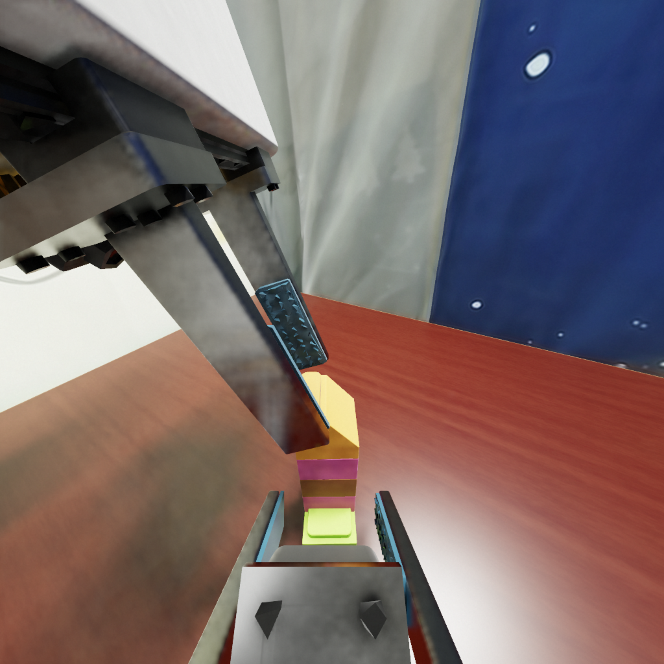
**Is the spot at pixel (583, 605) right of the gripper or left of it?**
right

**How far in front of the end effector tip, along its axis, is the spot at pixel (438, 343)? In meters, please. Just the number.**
0.247

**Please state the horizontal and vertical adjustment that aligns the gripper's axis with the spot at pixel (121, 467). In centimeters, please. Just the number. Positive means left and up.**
[19.6, -2.0]

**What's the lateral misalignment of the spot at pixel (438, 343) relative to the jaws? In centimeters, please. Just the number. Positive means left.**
-17.4

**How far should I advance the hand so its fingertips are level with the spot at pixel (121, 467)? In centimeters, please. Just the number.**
8.8

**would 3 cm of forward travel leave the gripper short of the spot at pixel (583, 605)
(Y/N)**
N

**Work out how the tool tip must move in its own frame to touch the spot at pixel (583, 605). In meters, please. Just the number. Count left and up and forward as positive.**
[-0.157, -0.066, 0.012]

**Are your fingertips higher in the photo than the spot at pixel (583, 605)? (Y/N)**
Y

